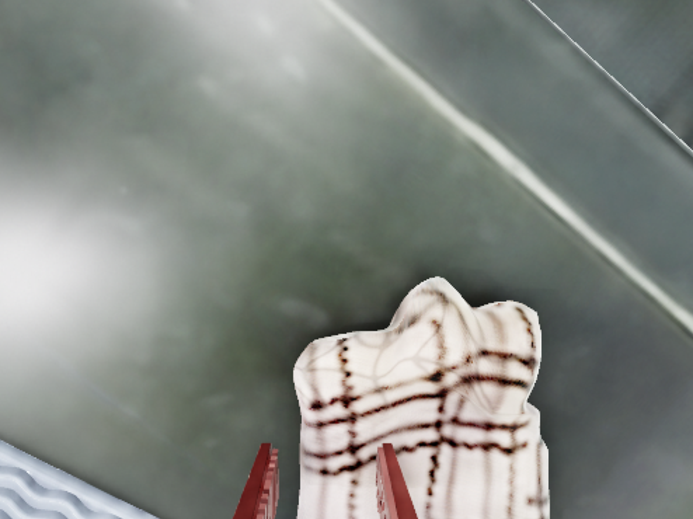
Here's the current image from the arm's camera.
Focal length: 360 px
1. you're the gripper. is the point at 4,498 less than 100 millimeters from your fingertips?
No.
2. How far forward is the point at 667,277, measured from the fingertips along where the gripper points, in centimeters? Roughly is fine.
Something like 3 centimeters.
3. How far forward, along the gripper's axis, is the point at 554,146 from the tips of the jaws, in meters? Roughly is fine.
Roughly 0.03 meters ahead of the tips.
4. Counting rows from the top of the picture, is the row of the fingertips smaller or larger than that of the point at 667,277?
The row number is larger for the fingertips.
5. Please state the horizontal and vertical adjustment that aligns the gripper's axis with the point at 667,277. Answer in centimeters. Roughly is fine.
The sideways and vertical offset from the gripper's axis to the point at 667,277 is 15 centimeters right and 7 centimeters up.
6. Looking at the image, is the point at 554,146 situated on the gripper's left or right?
That's right.
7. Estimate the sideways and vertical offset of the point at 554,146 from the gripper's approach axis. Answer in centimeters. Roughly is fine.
The gripper should go 10 centimeters right and 13 centimeters up.
